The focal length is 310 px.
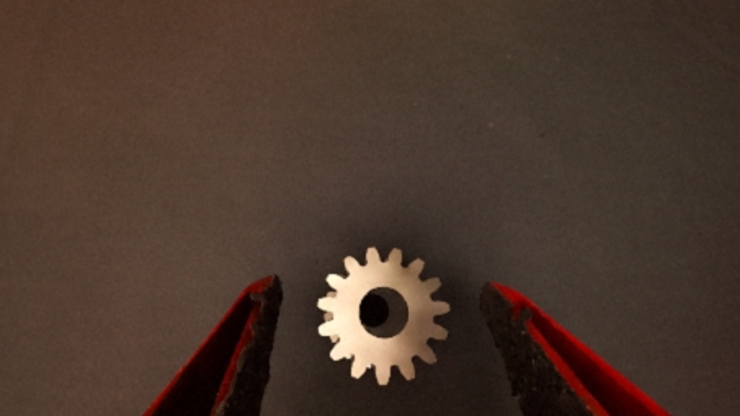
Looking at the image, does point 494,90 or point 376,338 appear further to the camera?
point 494,90

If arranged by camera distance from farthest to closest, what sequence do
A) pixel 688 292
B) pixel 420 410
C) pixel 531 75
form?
pixel 531 75 > pixel 688 292 > pixel 420 410

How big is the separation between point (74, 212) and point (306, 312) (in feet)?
0.424

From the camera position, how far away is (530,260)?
0.154 meters

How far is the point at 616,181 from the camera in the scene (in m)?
0.171

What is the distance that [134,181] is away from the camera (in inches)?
6.07

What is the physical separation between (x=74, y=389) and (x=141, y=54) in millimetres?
179

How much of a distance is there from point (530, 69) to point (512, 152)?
57 mm

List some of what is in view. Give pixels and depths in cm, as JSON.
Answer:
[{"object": "gear", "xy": [412, 289], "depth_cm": 9.6}]

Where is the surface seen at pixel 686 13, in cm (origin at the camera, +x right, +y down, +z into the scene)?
(19.5, -11.9, 21.1)

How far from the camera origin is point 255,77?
0.179 m

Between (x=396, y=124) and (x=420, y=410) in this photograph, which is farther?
(x=396, y=124)

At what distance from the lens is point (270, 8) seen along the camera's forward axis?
195mm

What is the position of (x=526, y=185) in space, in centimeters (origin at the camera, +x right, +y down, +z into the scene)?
(8.1, -1.1, 16.7)

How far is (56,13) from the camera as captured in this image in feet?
0.606

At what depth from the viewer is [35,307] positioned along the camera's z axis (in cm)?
13.2

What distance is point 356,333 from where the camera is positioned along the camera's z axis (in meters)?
0.091

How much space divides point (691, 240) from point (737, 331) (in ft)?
0.147
